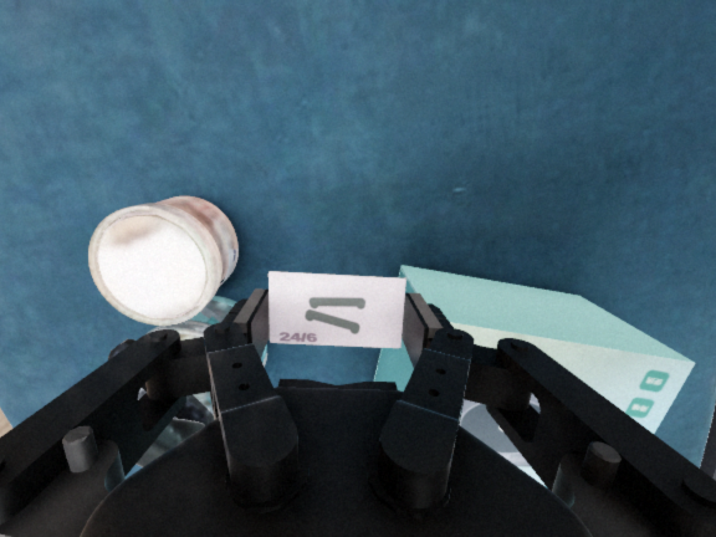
| the surface at (295, 412) vs the surface at (379, 344) nearer | The surface at (295, 412) |
| distance between the surface at (363, 302) and the surface at (379, 344) | 0.022 m |
| the small white box at (316, 302) camera depth | 0.137 m |
